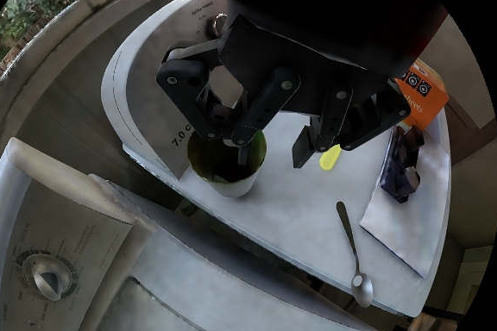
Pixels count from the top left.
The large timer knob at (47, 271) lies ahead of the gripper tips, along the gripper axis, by 0.015 m.
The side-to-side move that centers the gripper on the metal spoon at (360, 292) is 0.149 m right.
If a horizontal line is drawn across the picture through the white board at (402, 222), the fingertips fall above it.
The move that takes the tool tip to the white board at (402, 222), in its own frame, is 0.243 m right, 0.072 m down and 0.073 m forward.
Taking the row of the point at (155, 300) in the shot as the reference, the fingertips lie above it.
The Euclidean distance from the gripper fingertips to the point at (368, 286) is 0.237 m.
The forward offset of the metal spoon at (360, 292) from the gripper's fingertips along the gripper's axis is 0.082 m.
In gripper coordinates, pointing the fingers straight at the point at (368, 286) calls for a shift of 0.161 m right and 0.156 m down.
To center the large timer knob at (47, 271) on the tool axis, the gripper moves 0.255 m left and 0.132 m down.
